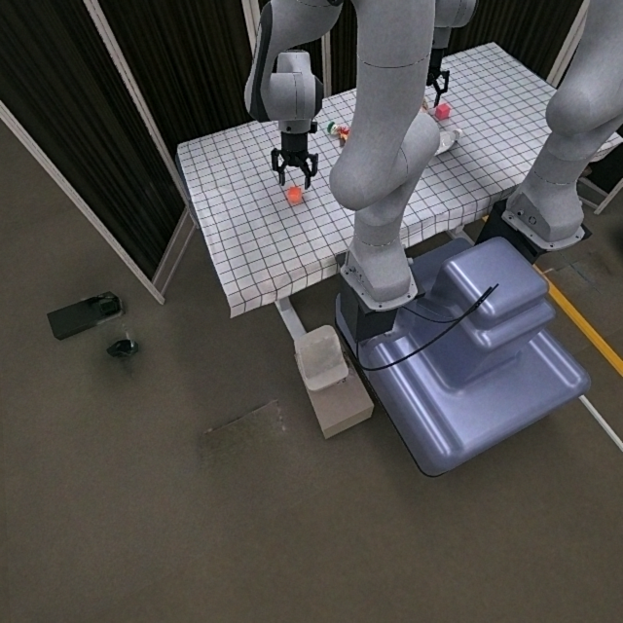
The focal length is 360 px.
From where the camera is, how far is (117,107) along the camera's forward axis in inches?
54.68

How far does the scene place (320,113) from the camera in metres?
1.365

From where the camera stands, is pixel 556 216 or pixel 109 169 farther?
pixel 109 169

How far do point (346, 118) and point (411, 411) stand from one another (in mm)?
1063

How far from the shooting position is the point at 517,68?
141.1cm

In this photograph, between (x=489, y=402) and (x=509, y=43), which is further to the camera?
(x=509, y=43)

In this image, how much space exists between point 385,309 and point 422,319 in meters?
0.310

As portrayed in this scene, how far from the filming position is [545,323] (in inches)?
38.04

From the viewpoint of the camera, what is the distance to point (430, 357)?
1225mm

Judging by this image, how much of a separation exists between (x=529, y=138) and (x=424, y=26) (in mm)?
944

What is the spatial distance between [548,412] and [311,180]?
1.061 m

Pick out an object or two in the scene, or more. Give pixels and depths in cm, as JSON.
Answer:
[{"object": "off-white plastic container", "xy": [316, 372], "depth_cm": 129.4}, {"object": "carton", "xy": [335, 411], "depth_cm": 136.1}, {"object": "computer case", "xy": [85, 311], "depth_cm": 183.7}]

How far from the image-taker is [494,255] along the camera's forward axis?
96.4 cm

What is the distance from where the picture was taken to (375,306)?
92.8 cm

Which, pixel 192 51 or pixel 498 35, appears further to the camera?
pixel 498 35

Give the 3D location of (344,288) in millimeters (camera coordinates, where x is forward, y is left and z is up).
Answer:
(1139, -102, 72)

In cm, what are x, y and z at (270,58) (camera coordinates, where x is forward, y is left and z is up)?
(71.6, 8.2, 49.8)

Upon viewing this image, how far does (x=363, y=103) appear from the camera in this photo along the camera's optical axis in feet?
1.921
